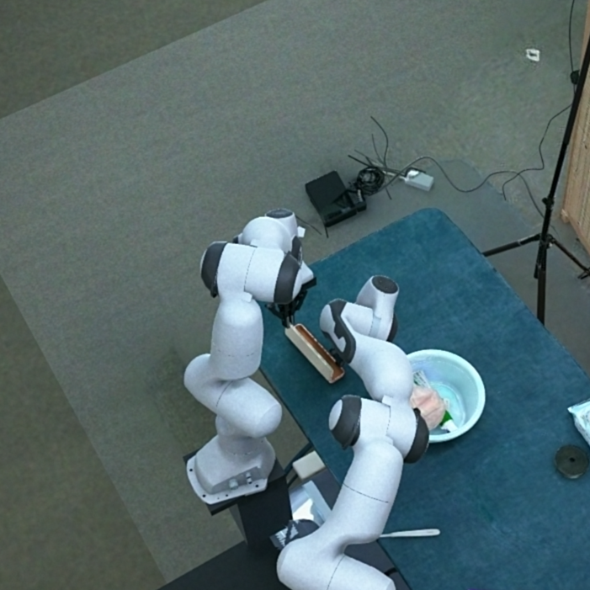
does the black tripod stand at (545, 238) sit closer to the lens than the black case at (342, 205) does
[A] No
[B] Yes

[B] Yes

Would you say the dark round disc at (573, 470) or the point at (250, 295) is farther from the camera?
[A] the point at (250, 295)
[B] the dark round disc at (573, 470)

[B] the dark round disc at (573, 470)

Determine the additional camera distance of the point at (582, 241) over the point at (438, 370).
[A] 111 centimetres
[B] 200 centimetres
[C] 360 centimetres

[A] 111 centimetres

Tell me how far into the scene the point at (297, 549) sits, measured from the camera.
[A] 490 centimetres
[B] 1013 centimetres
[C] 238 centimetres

[C] 238 centimetres

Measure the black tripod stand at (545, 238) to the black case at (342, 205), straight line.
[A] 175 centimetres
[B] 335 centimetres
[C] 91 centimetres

[C] 91 centimetres

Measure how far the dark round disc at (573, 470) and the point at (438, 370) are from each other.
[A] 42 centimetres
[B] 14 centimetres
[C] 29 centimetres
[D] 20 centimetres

[A] 42 centimetres

